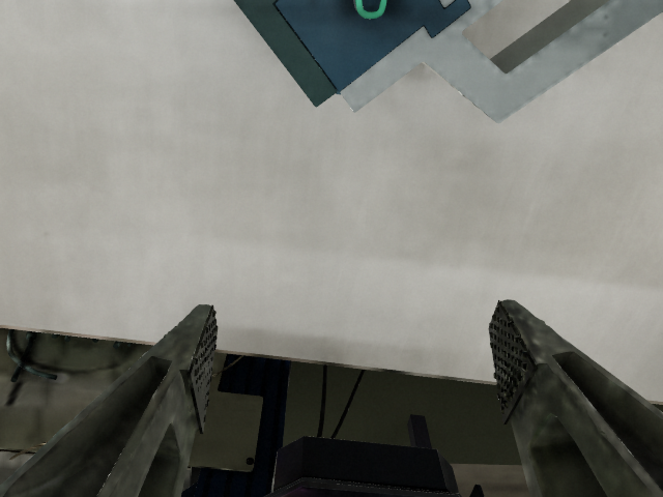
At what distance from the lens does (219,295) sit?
0.33 metres

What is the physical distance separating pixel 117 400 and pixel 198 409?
2.1cm

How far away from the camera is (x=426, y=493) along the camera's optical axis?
0.24 m

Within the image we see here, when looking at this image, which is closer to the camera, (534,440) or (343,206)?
(534,440)

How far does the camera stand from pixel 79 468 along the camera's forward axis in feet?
0.27

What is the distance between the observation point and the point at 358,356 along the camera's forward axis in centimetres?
35.8

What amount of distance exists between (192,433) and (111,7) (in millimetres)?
229

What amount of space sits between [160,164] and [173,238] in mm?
49

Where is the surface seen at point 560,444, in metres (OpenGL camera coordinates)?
(0.049, -0.042, -0.104)

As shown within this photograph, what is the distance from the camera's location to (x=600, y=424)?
0.268 ft

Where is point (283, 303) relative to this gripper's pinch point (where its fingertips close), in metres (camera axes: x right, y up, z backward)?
(-0.039, -0.021, -0.214)

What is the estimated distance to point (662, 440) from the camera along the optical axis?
0.270 ft

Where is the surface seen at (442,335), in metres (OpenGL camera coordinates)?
(0.079, -0.062, -0.350)

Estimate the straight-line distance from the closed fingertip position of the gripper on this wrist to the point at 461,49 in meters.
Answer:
0.11

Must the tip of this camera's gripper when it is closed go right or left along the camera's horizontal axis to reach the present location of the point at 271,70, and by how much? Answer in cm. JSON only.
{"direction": "left", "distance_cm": 3.8}

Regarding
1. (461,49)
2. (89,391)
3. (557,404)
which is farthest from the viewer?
(89,391)

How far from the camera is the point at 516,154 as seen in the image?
0.29 metres

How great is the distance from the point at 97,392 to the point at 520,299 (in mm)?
460

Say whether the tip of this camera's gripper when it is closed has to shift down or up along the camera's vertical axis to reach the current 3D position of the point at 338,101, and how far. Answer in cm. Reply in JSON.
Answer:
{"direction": "up", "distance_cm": 9.8}

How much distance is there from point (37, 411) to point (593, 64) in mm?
578

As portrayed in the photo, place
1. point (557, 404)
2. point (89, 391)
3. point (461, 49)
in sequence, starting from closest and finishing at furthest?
point (557, 404) → point (461, 49) → point (89, 391)

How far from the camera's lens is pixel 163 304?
336mm

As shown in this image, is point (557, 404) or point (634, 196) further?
point (634, 196)

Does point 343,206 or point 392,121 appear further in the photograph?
point 343,206

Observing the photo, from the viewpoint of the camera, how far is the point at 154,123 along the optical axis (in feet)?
0.91

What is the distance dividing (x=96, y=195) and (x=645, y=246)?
13.68 inches

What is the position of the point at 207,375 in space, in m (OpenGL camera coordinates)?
(-0.029, -0.030, -0.116)
